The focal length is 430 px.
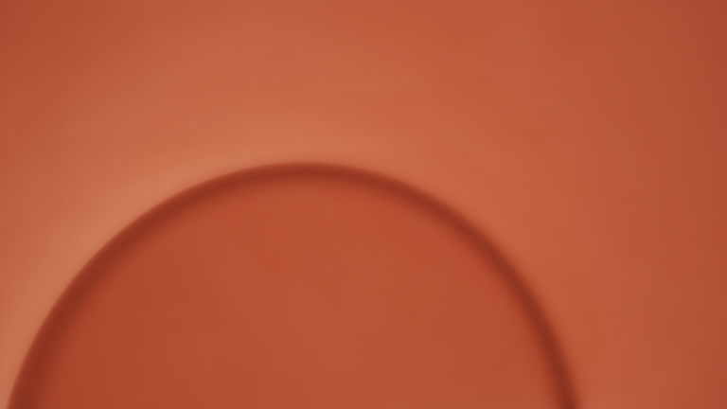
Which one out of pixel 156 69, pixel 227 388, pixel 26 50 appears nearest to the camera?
pixel 26 50

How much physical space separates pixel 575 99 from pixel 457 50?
32mm

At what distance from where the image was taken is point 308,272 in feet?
0.491

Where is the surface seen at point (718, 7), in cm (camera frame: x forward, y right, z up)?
(7.9, 6.5, 3.6)

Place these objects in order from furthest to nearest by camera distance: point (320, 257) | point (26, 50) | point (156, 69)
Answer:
point (320, 257)
point (156, 69)
point (26, 50)

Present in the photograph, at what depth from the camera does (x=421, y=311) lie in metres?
0.156

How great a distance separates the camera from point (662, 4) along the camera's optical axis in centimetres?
8.3

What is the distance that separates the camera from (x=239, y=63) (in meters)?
0.100

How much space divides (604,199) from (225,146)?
11.3cm

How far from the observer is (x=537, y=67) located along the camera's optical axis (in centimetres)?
10.4

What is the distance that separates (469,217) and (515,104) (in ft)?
0.201

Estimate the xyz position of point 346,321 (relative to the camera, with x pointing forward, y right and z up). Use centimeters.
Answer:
(14.7, -0.6, -4.0)

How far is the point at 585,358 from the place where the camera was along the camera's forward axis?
150mm

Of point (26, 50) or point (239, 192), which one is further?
point (239, 192)

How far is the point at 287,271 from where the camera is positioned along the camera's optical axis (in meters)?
0.148

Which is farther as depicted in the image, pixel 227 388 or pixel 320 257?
pixel 320 257

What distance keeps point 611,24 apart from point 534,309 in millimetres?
111

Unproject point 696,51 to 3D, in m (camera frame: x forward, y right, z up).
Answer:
(0.086, 0.067, 0.031)

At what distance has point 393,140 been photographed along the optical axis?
0.477 ft

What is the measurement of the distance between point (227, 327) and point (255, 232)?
0.033m

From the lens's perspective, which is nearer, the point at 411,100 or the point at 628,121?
the point at 628,121

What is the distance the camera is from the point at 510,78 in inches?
4.32

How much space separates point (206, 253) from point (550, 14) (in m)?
0.120
